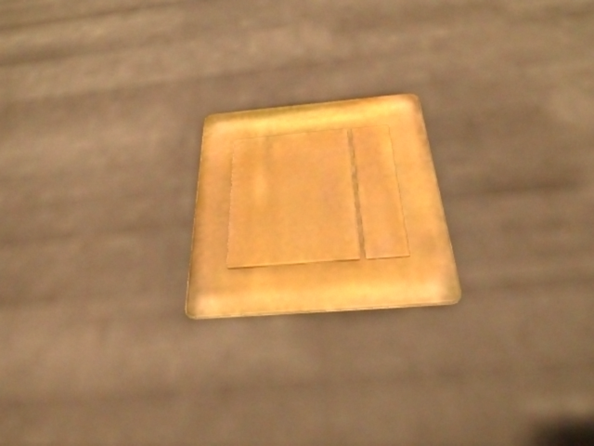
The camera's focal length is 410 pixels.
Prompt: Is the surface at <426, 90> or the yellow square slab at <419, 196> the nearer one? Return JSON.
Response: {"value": "yellow square slab at <419, 196>"}

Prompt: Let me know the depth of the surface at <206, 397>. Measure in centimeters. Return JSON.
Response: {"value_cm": 17.0}

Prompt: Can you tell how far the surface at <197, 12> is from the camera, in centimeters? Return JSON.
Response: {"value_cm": 28.9}

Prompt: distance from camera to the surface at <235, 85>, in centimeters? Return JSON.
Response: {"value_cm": 25.2}

